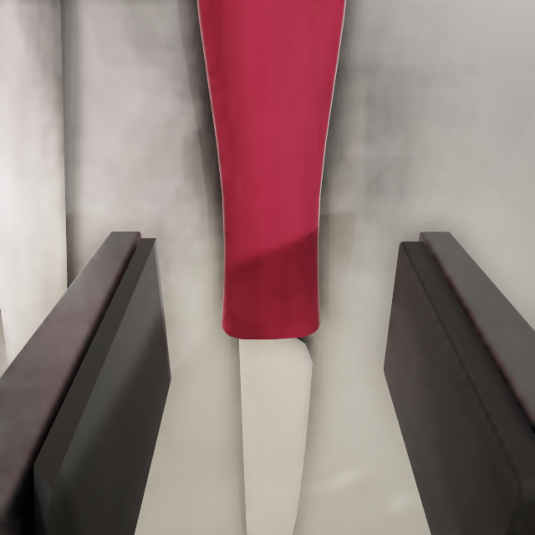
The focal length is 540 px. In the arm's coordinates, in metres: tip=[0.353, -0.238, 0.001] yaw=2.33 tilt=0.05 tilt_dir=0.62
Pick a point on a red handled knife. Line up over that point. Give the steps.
Red handled knife: at (282, 148)
Where the gripper would land: (278, 267)
Gap right in the picture ≈ 0.000 m
Gap up in the picture ≈ 0.021 m
Picture right, in the arm's axes = (cos(yaw), sin(yaw)) = (cos(2.33), sin(2.33)) = (-0.688, 0.725)
Picture up, in the arm's axes = (-sin(yaw), cos(yaw)) = (-0.725, -0.688)
Move = gap right · picture right + gap up · picture up = 0.000 · (-0.688, 0.725) + 0.021 · (-0.725, -0.688) = (-0.015, -0.014) m
Target = tip + move = (0.353, -0.238) + (-0.015, -0.014) = (0.338, -0.252) m
Length of the move = √((-0.015)² + (-0.014)²) = 0.021 m
Already lined up (within 0.02 m)? 0.021 ≥ 0.02, so no
